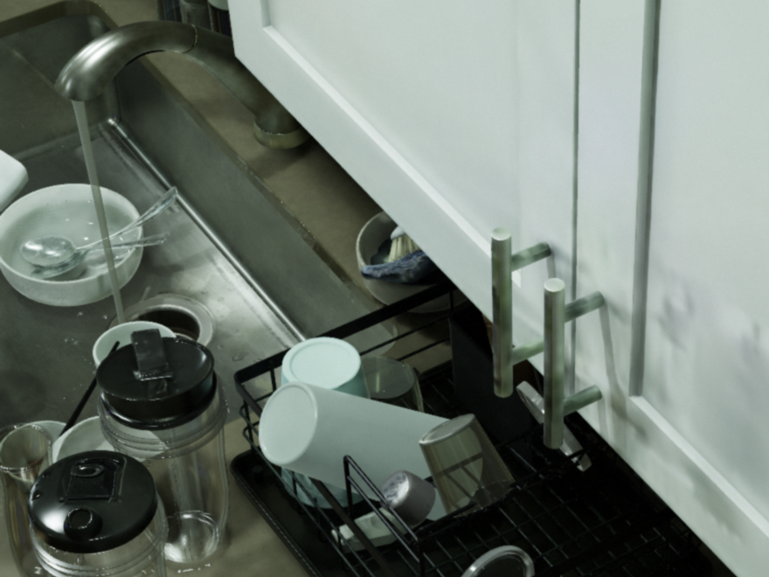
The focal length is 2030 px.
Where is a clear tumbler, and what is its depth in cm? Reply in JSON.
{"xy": [467, 452], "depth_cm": 154.2}
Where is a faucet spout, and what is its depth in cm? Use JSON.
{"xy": [114, 50], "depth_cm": 198.3}
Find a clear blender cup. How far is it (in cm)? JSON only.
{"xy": [185, 494], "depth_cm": 168.3}
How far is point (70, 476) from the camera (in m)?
1.553
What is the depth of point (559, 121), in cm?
113.3
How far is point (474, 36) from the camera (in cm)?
119.3
